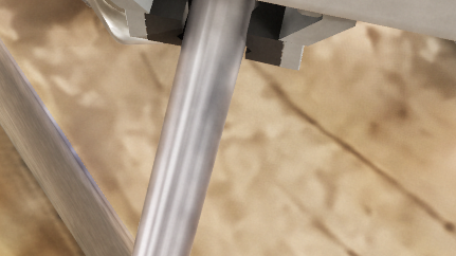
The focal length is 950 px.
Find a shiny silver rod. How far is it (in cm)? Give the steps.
Position in the image: (188, 167)
Edges: (157, 144), (215, 158)
Apparent size = √((215 − 157)² + (158 − 144)²) = 60 px
True size ≈ 1.4 cm
Depth = focal length × true size / apparent size = 950 × 1.4 / 60 = 22.2 cm
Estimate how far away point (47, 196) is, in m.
0.523
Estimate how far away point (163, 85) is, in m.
0.404
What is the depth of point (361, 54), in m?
0.422
